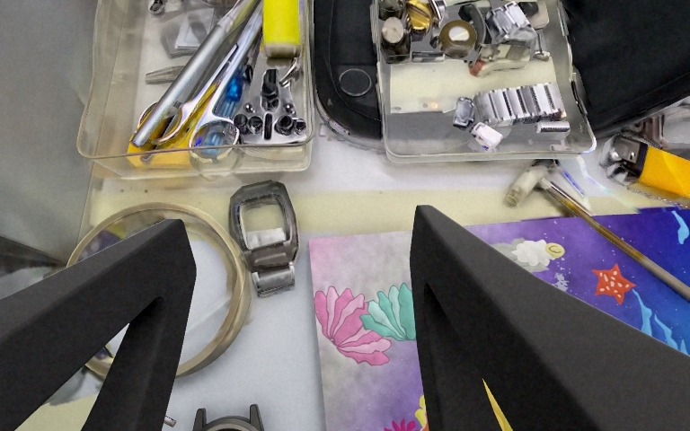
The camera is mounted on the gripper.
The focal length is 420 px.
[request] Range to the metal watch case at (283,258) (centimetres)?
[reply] about 21.7 centimeters
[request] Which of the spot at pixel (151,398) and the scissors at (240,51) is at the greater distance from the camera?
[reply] the scissors at (240,51)
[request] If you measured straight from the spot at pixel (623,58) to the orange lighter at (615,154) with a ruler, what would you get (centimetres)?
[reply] about 5.1 centimeters
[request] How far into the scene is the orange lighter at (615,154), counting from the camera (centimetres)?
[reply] about 23.5 centimeters
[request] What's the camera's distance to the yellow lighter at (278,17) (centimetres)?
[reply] about 24.1 centimeters
